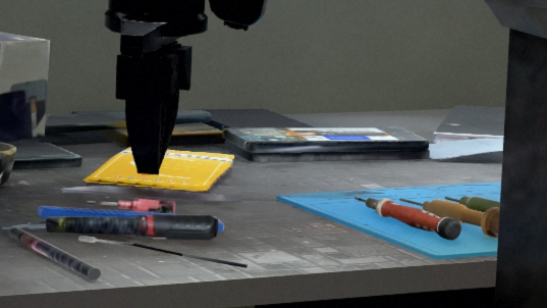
- the yellow pack at (170,171) / the thin pen at (46,247) distance: 0.30 metres.
- the opened phone at (260,138) camera range: 1.94 metres.
- the thin pen at (46,247) depth (from camera): 1.52 metres.
- the yellow pack at (170,171) distance to camera: 1.81 metres.
- point (2,120) depth beyond the black marker pen at (120,224): 0.32 metres.
- distance from camera to point (529,295): 1.47 metres.
